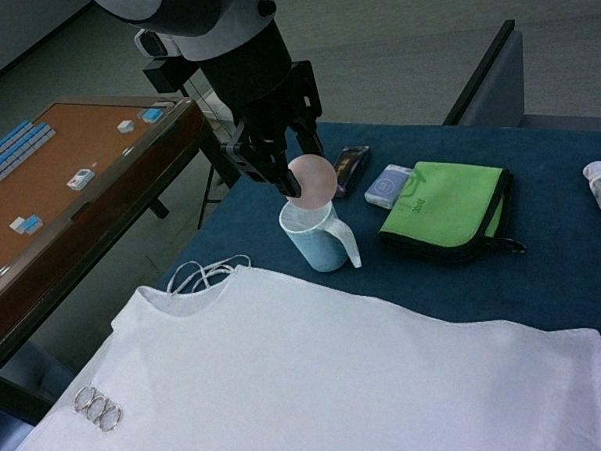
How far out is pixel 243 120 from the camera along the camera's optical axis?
1.239ft

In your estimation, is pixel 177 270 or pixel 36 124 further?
pixel 36 124

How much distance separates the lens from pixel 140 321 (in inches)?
28.11

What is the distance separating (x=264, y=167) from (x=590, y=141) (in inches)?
19.31

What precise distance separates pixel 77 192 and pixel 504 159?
3.560 ft

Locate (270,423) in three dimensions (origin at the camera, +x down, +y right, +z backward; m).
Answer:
(0.237, -0.036, -0.513)

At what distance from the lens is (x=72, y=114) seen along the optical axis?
1.658 meters

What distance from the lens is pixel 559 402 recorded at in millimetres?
415

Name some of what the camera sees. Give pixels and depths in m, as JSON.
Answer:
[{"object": "light blue cup", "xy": [325, 250], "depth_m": 0.588}, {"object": "pale pink ball", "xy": [320, 193], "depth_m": 0.454}, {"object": "dark wrapped snack", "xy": [350, 171], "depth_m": 0.734}]

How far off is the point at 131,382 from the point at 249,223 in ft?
1.040

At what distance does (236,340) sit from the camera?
2.006 feet

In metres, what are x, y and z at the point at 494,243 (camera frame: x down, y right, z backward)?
(0.023, 0.243, -0.534)

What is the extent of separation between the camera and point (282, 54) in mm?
359

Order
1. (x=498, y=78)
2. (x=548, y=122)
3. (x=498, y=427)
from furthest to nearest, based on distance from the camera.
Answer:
1. (x=548, y=122)
2. (x=498, y=78)
3. (x=498, y=427)

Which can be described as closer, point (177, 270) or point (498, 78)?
point (177, 270)

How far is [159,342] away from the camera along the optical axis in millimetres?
667

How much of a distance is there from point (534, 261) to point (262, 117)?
37.2cm

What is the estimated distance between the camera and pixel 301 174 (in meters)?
0.450
